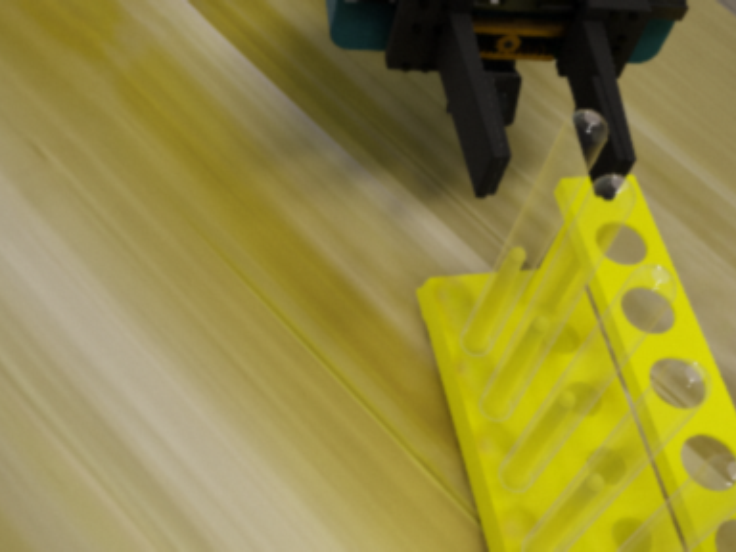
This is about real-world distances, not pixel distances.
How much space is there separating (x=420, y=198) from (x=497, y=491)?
0.164m

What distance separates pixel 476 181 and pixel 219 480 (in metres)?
0.161

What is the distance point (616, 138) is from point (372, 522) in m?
0.181

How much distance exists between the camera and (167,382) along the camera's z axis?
0.452m

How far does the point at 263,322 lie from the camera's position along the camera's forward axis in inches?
18.78

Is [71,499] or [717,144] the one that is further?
[717,144]

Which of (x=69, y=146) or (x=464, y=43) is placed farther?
(x=69, y=146)

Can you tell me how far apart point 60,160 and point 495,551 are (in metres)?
0.270

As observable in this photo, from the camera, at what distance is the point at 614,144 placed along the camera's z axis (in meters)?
0.378

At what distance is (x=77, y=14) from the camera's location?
1.845 feet

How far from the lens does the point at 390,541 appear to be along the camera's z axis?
0.430 meters

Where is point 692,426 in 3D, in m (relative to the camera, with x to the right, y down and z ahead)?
(0.116, 0.054, 0.380)

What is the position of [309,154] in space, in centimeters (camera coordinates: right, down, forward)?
(-2.9, -6.1, 53.7)

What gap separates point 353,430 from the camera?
45.5 cm

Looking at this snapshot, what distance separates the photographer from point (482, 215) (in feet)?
1.754

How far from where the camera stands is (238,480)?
0.433 metres

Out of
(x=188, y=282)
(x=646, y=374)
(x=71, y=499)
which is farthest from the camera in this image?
(x=188, y=282)
